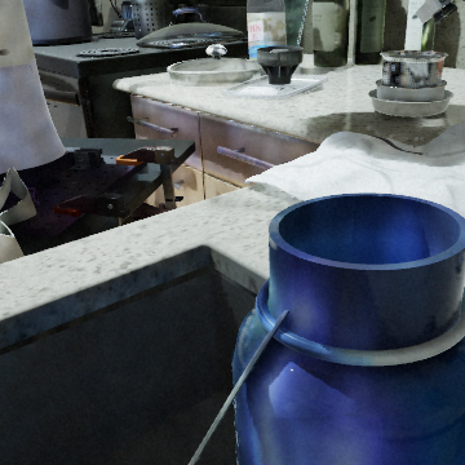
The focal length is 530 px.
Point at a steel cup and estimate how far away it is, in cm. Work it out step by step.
Pixel: (407, 66)
Edge pixels: (382, 69), (442, 69)
Size in pixels = 442 - 382 = 60 px
Physical size: about 9.0 cm
Distance = focal length * physical size / size in pixels = 530 * 9.0 / 60 = 79.5 cm
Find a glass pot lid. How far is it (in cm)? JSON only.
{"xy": [203, 70], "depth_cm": 112.2}
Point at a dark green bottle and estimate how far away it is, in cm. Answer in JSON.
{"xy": [363, 41], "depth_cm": 129.7}
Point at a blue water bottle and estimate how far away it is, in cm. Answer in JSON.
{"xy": [371, 317], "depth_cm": 15.6}
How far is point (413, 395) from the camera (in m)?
0.16
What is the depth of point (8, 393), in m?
0.36
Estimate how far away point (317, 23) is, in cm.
128.4
